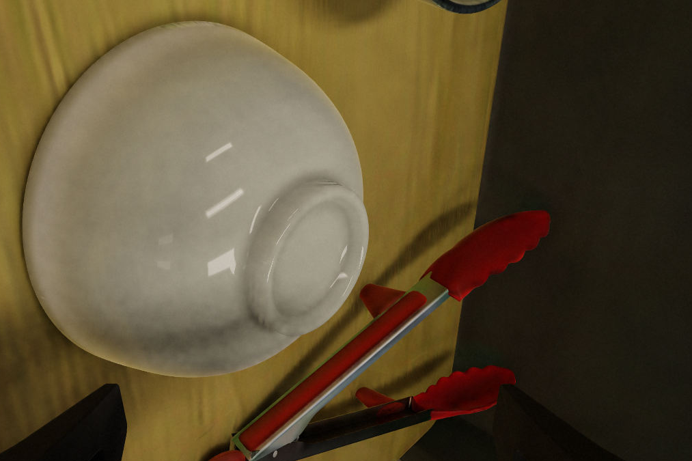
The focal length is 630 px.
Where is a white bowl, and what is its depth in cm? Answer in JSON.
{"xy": [195, 271], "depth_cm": 17.8}
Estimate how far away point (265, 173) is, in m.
0.182
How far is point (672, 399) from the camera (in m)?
0.367
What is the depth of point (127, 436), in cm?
25.3
